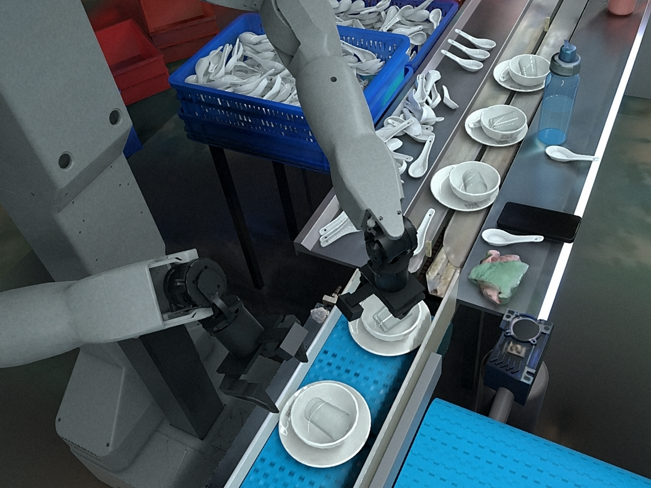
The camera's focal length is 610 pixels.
Q: Estimate the distance from the camera to pixel 150,340.
(A) 0.74 m
(B) 2.63 m
(C) 1.39 m
(D) 0.39 m
A: (C) 1.39 m
Q: Estimate the distance from the camera to the small drinking glass at 324,418.
(A) 0.52 m
(B) 0.27 m
(C) 1.00 m
(D) 1.92 m
A: (C) 1.00 m
Q: Estimate the distance from the camera to the dark blue gear motor at 520,382.
(A) 1.97 m
(B) 0.56 m
(C) 1.05 m
(D) 0.30 m
A: (C) 1.05 m
Q: Estimate the distance from the camera to pixel 520,244.
(A) 1.29 m
(B) 2.49 m
A: (A) 1.29 m
Q: Estimate the distance from the camera to pixel 262,71.
(A) 3.63 m
(B) 1.91 m
A: (B) 1.91 m
Q: Estimate the distance from the camera to pixel 635,331.
(A) 2.08 m
(B) 3.77 m
A: (A) 2.08 m
Q: Which has the larger depth value, pixel 457,6 or pixel 291,471?
(A) pixel 291,471
(B) pixel 457,6
A: (B) pixel 457,6
Q: What's the depth to pixel 175,271?
(A) 0.81 m
(B) 3.11 m
(C) 1.58 m
(D) 6.10 m
A: (A) 0.81 m
